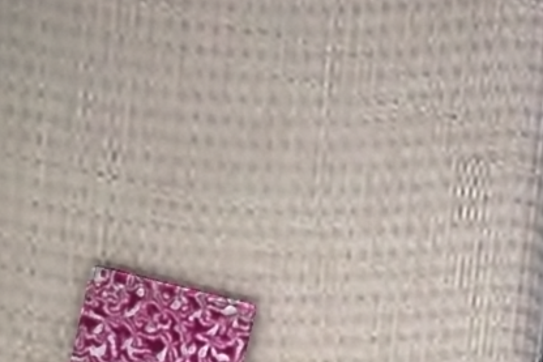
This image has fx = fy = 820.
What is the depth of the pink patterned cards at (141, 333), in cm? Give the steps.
Physical span ≈ 8.7 cm
Endpoints: (79, 319), (243, 358)
Span in pixels = √((243 − 79)² + (358 − 319)²) = 169 px
Distance = focal length × physical span ÷ span in pixels = 820 × 8.7 ÷ 169 = 42.2 cm
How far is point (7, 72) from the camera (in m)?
0.42
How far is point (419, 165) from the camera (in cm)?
43.1
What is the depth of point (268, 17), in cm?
42.0
